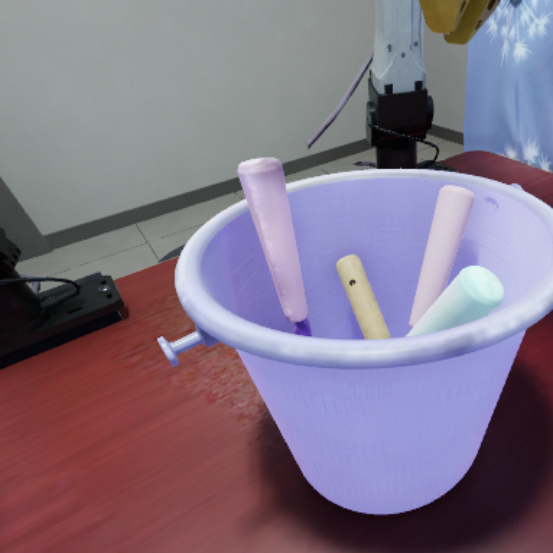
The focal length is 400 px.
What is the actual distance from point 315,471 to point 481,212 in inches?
8.11

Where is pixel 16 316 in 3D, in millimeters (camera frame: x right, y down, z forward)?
(-247, 47, 485)

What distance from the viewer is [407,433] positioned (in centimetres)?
18.8

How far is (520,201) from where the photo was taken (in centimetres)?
22.4

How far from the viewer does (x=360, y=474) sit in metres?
0.219

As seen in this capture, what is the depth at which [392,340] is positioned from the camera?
0.480 feet

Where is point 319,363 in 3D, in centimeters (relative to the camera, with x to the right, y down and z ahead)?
(1.7, 3.3, 14.9)

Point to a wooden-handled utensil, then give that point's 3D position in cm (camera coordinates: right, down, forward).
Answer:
(363, 293), at (6.5, 1.3, 29.5)

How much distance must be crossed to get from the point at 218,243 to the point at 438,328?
0.141 metres

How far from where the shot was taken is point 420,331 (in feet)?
0.617

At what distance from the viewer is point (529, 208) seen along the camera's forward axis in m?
0.216

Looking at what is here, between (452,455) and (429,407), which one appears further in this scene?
(452,455)

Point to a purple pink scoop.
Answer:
[267,205]

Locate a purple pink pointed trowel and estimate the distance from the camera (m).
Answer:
[459, 202], 0.238 m

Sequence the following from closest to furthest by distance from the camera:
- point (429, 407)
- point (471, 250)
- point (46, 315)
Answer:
point (429, 407)
point (471, 250)
point (46, 315)

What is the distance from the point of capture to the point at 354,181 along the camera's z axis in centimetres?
30.0

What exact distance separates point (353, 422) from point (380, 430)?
15mm

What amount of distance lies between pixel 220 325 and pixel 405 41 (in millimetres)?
463

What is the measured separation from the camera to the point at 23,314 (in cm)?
49.0
